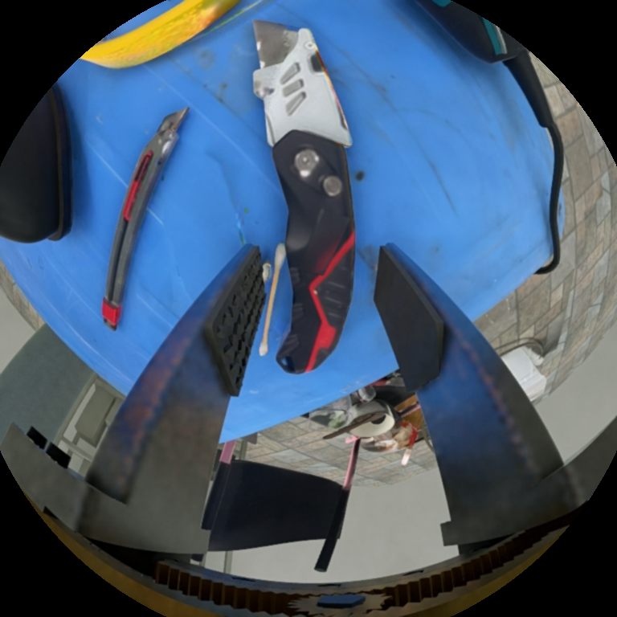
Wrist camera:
[request] Find the depth of the surface at (165,139). (in cm)
[reply] 6.6 cm.
[request] From the viewpoint of this shot, is the folding utility knife seen at (311,149) under 4 cm away? Write 1 for yes and 0 for no.
[reply] 0
[request] What is the direct line distance between the surface at (388,328) and the surface at (250,330) in cm?
[reply] 4.6 cm.
[request] Checking: how far is the cotton swab seen at (278,263) from my camera right now in cm?
[reply] 10.7 cm.
[request] Say the depth of the surface at (455,487). (in cm)
[reply] 3.0 cm.
